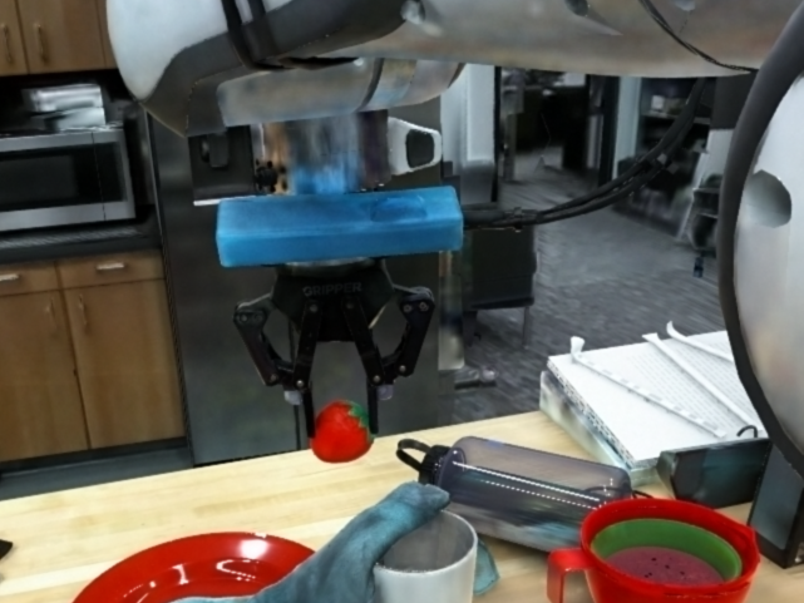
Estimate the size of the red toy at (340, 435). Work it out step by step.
Real size ≈ 4.4 cm
Opposite edges: (330, 403), (349, 462)
Size in pixels = √((349 - 330)² + (462 - 403)²) = 62 px
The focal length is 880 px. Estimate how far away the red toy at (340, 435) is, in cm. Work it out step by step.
Depth = focal length × real size / size in pixels = 880 × 4.4 / 62 = 62.5 cm
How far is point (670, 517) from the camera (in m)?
0.794
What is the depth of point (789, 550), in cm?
80.8
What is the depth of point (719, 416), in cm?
101.4
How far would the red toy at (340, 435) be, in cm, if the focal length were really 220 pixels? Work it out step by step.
Depth = focal length × real size / size in pixels = 220 × 4.4 / 62 = 15.6 cm
